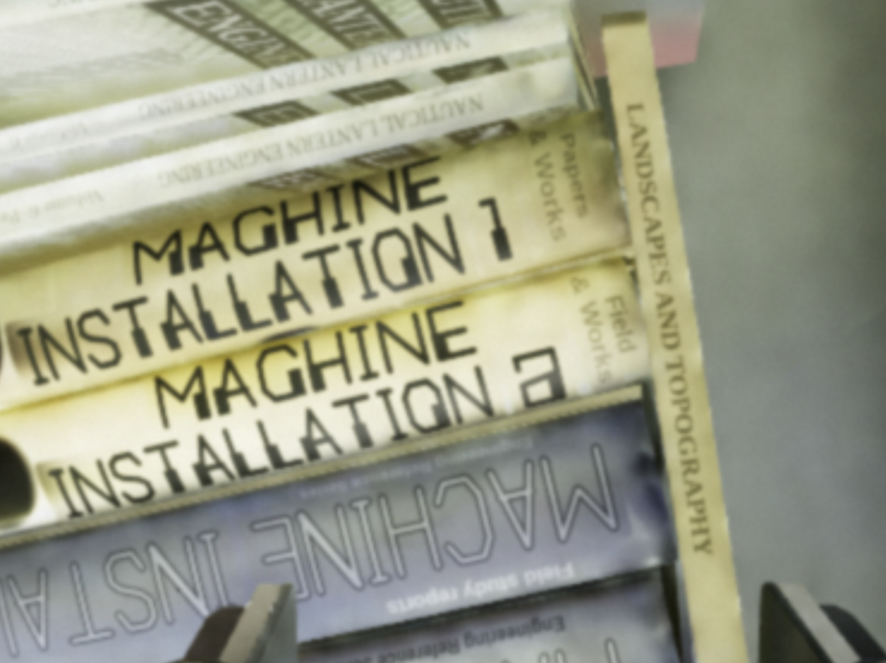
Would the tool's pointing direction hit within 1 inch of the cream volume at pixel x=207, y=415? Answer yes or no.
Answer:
No
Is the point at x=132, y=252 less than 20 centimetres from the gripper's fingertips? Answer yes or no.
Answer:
Yes
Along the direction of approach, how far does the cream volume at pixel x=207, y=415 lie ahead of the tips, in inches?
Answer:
1 inch
